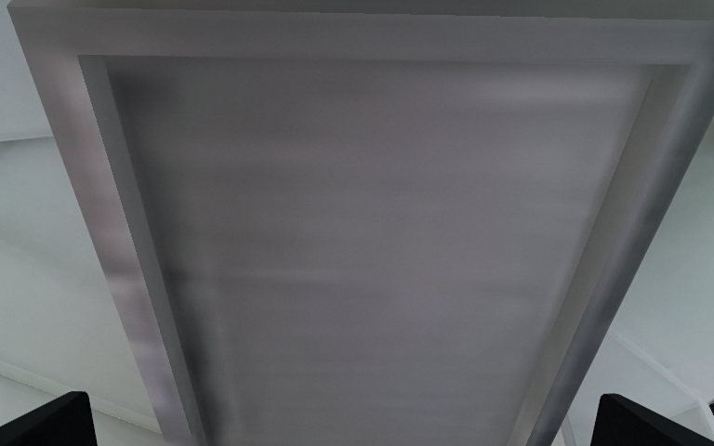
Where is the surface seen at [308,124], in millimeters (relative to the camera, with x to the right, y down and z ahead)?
(-3, -6, 41)

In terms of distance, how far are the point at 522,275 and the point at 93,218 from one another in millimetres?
33

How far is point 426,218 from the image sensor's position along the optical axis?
4.7 centimetres

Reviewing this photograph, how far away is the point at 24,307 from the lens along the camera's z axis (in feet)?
1.336

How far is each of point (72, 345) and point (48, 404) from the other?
13.73 inches

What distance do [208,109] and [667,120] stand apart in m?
0.028

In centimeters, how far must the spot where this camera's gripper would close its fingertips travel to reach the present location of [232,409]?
5.2

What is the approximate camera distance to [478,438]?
0.071 metres

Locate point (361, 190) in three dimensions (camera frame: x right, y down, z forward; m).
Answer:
(0.000, -0.002, 0.045)

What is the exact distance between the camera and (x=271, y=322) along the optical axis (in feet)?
0.181

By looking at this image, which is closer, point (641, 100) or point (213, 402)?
point (641, 100)

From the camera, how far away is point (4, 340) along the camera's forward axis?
386mm

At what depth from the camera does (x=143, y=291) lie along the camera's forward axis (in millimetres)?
47

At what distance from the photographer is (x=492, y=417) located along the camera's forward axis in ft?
0.224

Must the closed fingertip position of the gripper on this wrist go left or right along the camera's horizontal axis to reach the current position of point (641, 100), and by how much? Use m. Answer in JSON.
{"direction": "right", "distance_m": 0.020}

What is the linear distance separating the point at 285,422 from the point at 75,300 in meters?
0.414

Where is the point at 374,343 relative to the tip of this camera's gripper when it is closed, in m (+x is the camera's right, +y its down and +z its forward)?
(0.003, -0.024, -0.055)

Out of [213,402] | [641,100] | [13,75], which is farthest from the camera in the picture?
[13,75]

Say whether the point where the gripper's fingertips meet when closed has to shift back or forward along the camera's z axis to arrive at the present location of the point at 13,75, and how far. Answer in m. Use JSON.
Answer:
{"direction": "forward", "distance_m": 0.205}

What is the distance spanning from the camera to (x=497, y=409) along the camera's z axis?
67mm

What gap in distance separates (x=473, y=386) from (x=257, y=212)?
31 mm

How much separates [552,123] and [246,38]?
0.82 inches

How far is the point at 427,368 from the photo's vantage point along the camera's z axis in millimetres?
61

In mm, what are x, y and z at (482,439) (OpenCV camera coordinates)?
(14, 24, 71)

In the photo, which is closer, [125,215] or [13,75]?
[125,215]

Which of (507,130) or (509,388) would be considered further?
(509,388)

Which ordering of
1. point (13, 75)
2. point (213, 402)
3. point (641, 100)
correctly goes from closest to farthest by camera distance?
point (641, 100) → point (213, 402) → point (13, 75)
